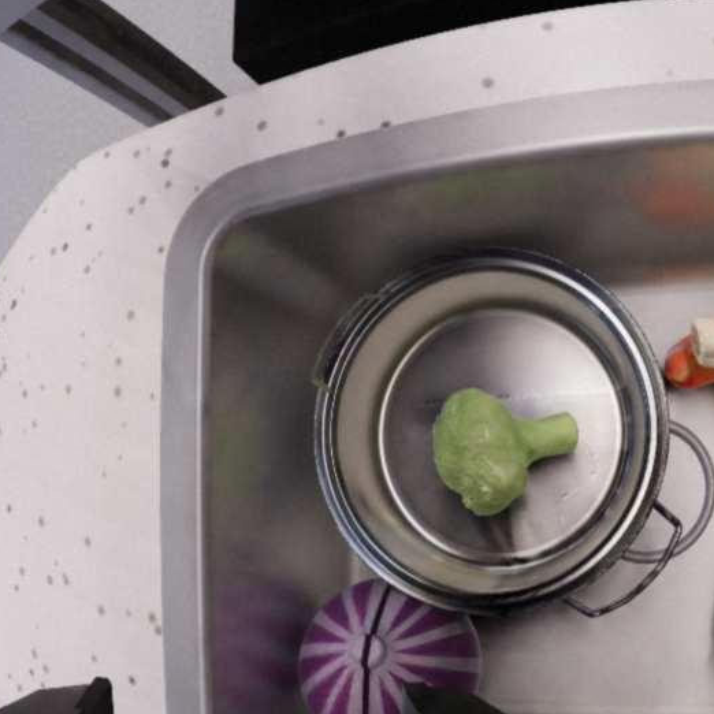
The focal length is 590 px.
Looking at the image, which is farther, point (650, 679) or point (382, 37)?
point (382, 37)

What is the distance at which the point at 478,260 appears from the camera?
0.532ft

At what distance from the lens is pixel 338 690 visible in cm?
13.8

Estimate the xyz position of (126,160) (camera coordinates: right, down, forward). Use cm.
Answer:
(-7.4, -6.6, 17.7)

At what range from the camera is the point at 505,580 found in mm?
158

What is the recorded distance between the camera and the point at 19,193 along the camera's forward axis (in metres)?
1.11

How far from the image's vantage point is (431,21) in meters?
0.32

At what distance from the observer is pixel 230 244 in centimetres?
15.7

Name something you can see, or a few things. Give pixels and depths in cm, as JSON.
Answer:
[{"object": "metal pan", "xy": [601, 372], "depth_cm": 17.1}, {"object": "green broccoli", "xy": [479, 457], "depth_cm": 15.0}]

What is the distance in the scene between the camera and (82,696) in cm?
7.4

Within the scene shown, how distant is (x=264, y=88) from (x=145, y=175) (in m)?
0.05

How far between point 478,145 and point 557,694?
161mm

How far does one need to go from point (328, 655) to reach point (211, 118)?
15.8 centimetres

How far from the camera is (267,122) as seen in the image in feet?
0.51

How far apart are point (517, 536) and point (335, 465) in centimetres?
6.1

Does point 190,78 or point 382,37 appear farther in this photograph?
point 190,78

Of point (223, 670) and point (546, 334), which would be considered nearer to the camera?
point (223, 670)

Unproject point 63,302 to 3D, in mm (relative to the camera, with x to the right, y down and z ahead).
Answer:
(-96, -19, 178)
